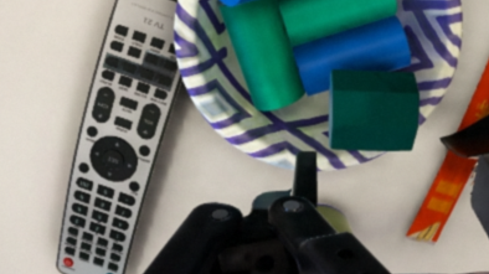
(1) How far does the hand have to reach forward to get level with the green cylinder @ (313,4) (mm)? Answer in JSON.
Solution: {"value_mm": 79}
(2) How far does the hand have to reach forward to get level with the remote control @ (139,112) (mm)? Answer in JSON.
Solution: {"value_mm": 76}
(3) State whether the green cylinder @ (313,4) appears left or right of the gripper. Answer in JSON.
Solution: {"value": "left"}
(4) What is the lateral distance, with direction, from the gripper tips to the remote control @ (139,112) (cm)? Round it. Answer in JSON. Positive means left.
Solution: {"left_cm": 13}
